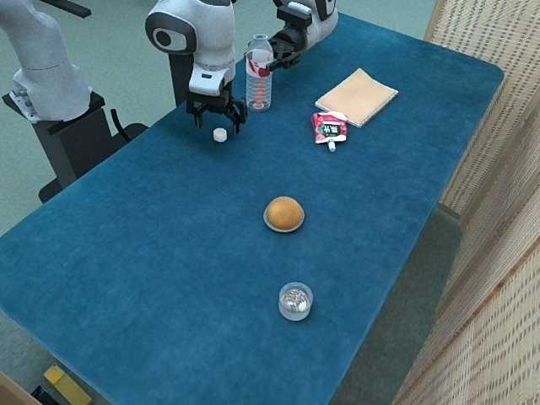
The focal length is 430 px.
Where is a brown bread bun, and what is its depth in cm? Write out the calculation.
Location: (280, 207)
Endpoints: (266, 213), (301, 213)
Size in pixels = 301 − 266 = 35 px
Actual size ≈ 7.4 cm
Distance = focal length × actual size ÷ size in pixels = 430 × 7.4 ÷ 35 = 90.9 cm
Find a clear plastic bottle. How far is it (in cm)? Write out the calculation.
Location: (254, 95)
Endpoints: (259, 26), (259, 111)
Size in pixels = 111 − 26 = 85 px
Actual size ≈ 21.6 cm
Distance = focal length × actual size ÷ size in pixels = 430 × 21.6 ÷ 85 = 109.3 cm
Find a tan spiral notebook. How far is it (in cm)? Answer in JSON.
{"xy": [349, 99], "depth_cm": 121.8}
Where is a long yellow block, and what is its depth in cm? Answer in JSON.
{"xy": [72, 393], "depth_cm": 132.8}
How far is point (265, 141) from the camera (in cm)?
110.0
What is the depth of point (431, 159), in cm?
107.9
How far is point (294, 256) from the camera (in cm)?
87.6
